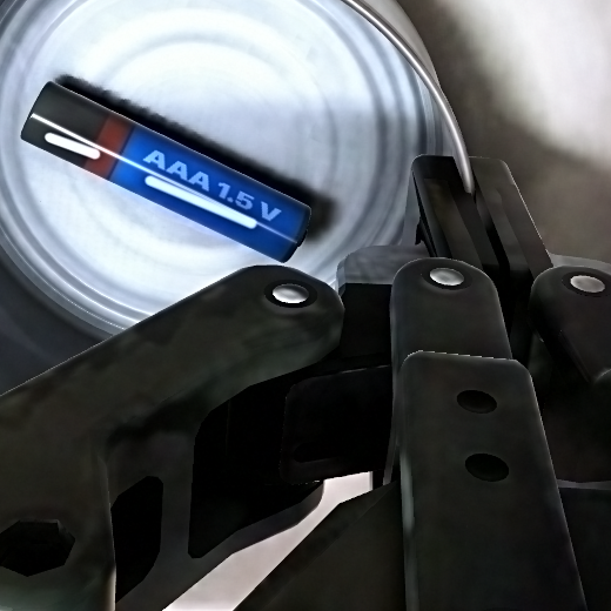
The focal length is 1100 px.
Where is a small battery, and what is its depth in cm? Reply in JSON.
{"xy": [175, 169], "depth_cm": 17.6}
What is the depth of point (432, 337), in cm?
11.2
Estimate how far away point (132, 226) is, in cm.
19.3
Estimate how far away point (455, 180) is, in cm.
15.6
